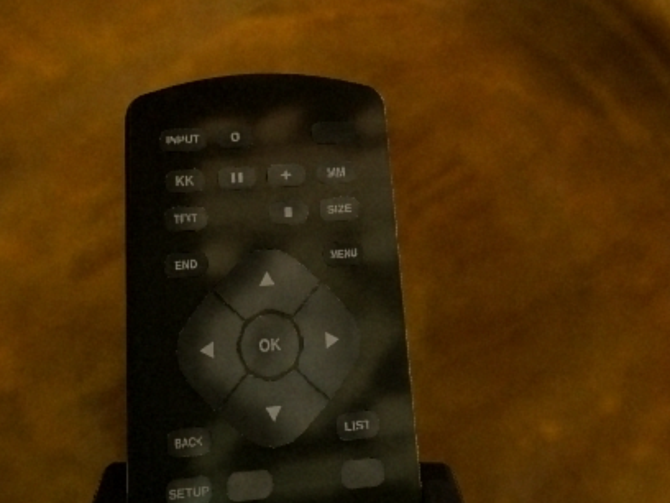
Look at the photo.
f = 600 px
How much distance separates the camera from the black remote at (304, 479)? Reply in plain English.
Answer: The depth is 112 millimetres.
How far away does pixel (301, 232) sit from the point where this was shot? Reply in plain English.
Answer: Approximately 117 millimetres.
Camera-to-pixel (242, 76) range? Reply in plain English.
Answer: About 118 millimetres.
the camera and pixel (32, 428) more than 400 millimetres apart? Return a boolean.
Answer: false
